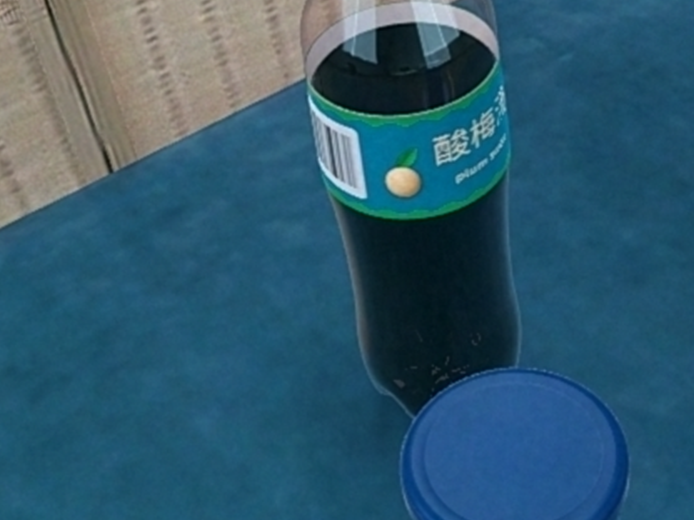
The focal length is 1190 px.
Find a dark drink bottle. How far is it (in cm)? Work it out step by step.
Position in the image: (401, 180)
Edge pixels: (318, 159), (508, 133)
Span in pixels = √((508 - 318)² + (159 - 133)²) = 192 px
Physical span ≈ 6.2 cm
Depth = focal length · physical span / span in pixels = 1190 · 6.2 / 192 = 38.4 cm
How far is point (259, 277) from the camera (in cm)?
54.1
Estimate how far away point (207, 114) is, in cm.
132.0
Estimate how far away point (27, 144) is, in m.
1.222
